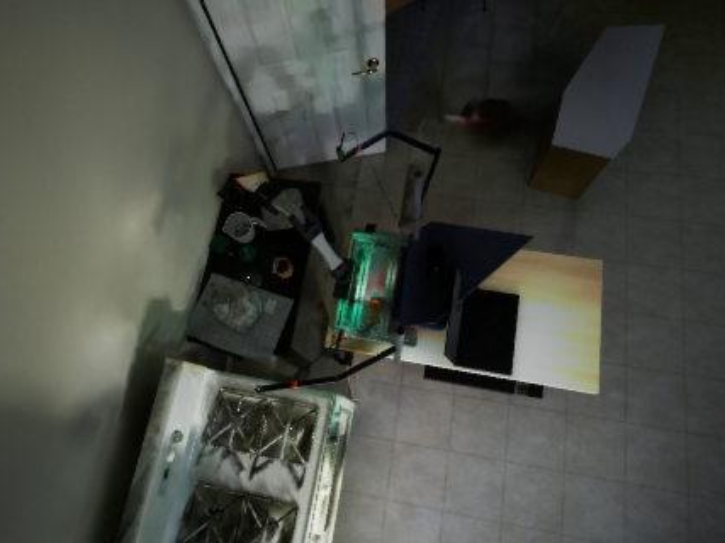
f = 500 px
* **3D distance between the grey woven placemat seen at (275, 311) and the surface at (615, 109) (feet):** 7
* **the translucent jug seen at (240, 223) camera depth (feet):** 8
* **depth at the surface at (615, 109) (feet):** 9
* **the grey woven placemat seen at (275, 311) depth (from camera) (feet):** 8
* **the surface at (146, 83) distance to camera (feet):** 6
* **nearest to cam (the surface at (68, 136)|the surface at (192, 206)):** surface at (68, 136)
* **closer to viewer the surface at (506, 246) vs the surface at (75, 67):** surface at (75, 67)
